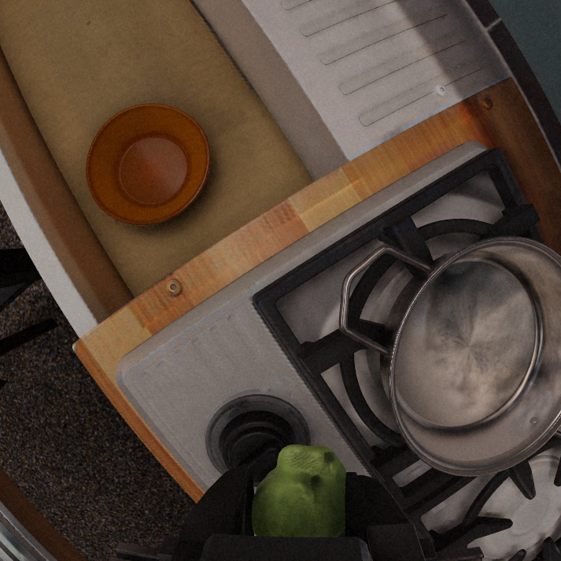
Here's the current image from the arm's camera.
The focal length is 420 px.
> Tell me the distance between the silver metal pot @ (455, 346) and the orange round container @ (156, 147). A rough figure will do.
It comes to 22 cm.
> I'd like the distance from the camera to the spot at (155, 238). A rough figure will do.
That's 27 cm.
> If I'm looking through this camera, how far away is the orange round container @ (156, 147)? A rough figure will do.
That's 27 cm.
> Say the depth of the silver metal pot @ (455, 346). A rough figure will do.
17 cm from the camera.
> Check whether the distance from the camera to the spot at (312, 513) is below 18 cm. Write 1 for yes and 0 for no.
1
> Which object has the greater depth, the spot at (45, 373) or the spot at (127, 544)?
It's the spot at (45, 373).
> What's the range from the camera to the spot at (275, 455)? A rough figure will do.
Somewhere near 17 cm.
